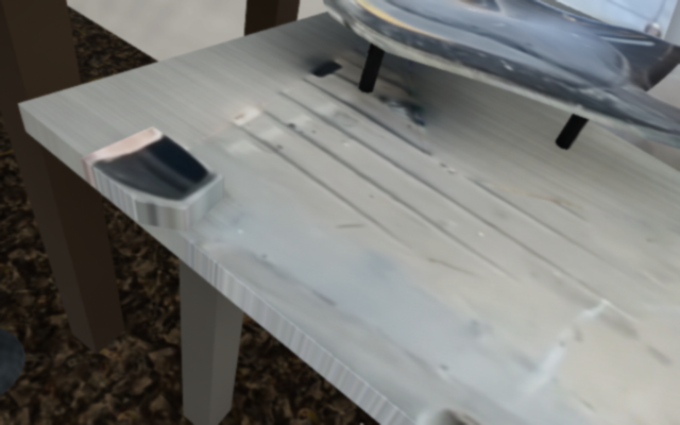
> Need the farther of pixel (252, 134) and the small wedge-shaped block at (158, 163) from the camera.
pixel (252, 134)
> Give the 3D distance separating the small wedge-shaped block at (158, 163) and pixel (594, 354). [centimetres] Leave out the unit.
29.1
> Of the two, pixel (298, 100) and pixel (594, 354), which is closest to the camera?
pixel (594, 354)
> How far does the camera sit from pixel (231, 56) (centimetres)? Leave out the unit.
45.1
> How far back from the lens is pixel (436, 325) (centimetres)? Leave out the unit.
30.9
